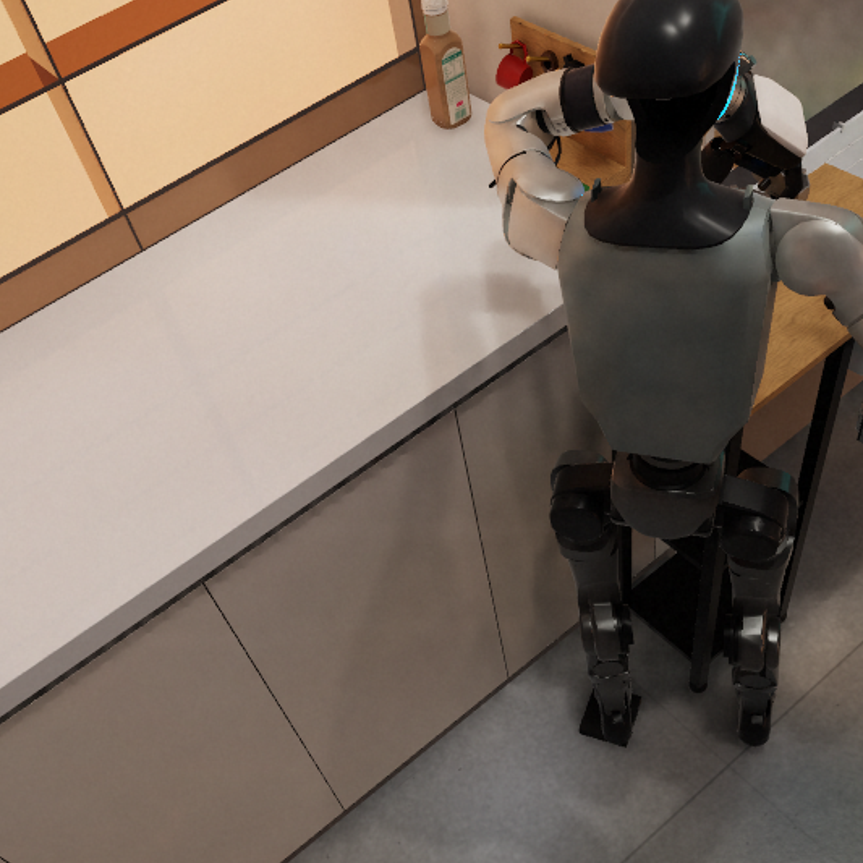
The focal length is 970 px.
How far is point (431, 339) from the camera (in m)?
1.285
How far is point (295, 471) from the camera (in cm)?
118.2
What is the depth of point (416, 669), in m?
1.640
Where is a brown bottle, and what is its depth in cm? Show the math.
Location: (455, 97)
Endpoints: (435, 9), (454, 127)
Span in the image = sqrt((454 - 435)**2 + (127 - 9)**2) = 120 px
True span ~ 17.6 cm
Distance from the camera = focal length * true span / span in the image = 970 * 17.6 / 120 = 142.3 cm
